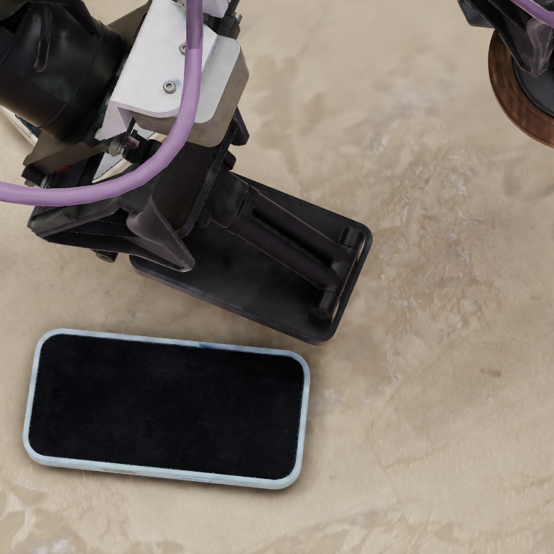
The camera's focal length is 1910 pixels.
Judging by the image, how wide do you think the phone at 124,430 is? Round it.
8 centimeters
What's the overall length of the phone at 124,430? Round it.
15 centimeters
How far away does the phone at 124,430 sit from the point where this was shot? Round it.
103 centimeters
